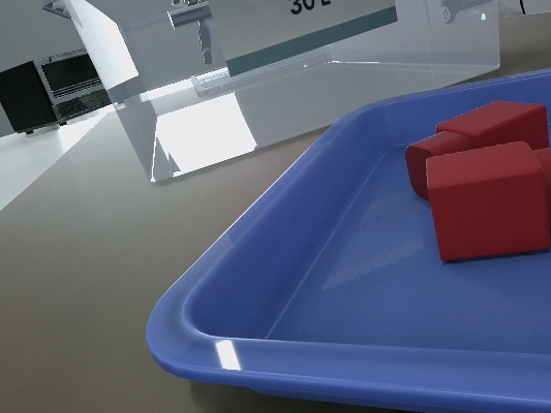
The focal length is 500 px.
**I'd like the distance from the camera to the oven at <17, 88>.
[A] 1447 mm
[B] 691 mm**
[A] 1447 mm

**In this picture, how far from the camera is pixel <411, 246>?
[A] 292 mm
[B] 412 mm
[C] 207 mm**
[C] 207 mm

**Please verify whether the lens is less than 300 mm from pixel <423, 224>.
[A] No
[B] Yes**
[B] Yes

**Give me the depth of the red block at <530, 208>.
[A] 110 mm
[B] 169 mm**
[B] 169 mm

